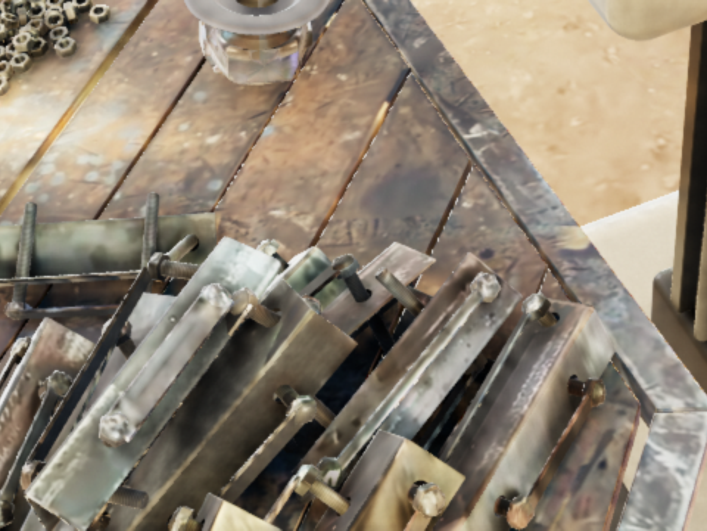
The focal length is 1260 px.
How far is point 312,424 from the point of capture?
0.631 m

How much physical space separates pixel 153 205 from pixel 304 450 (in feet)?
0.568

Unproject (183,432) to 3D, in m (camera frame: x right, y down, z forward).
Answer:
(-0.076, 0.074, 0.560)

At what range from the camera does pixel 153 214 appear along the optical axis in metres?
0.703

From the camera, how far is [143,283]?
591 millimetres

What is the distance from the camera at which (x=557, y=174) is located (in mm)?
1586

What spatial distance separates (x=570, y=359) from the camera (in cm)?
60.2

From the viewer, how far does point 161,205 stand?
0.744m

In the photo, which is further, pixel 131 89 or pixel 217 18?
pixel 131 89

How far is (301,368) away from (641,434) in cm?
60.5

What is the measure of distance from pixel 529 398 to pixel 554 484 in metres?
0.043

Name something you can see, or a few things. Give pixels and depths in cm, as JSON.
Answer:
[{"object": "steel bracket", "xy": [47, 488], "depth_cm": 50.4}, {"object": "metal hardware", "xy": [18, 309], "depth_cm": 69.0}]

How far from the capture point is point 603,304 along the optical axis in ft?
2.142

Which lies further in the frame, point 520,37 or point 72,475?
point 520,37

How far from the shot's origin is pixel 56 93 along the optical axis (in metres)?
0.824

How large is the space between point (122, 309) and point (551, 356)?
0.663ft

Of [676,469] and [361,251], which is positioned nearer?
[676,469]

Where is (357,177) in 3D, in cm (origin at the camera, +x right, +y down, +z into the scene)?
(0.2, -5.1, 73.6)
